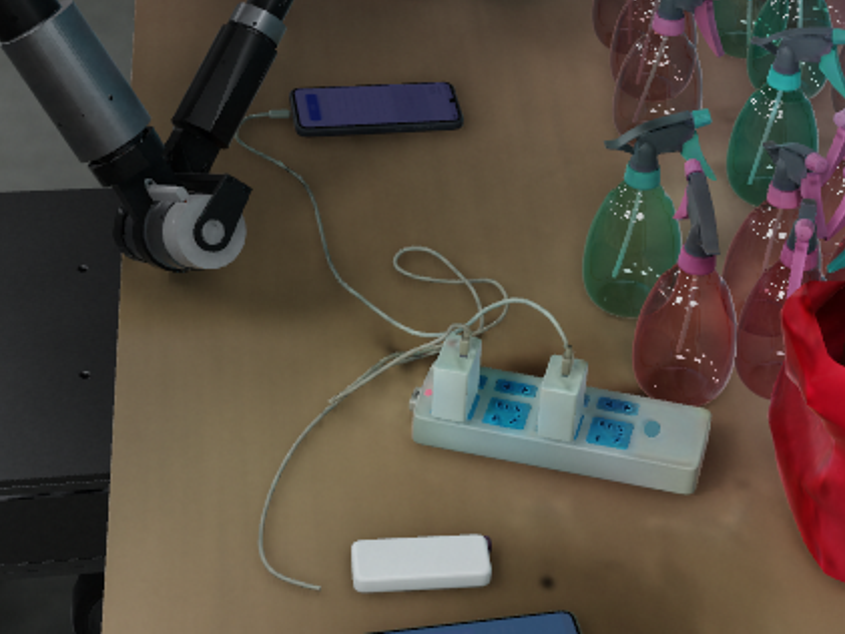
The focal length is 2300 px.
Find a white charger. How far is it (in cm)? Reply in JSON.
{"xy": [565, 376], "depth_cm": 182.0}
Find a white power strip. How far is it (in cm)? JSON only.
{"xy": [609, 436], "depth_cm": 184.7}
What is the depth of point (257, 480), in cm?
180.2
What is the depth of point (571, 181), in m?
2.187
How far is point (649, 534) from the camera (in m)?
1.800
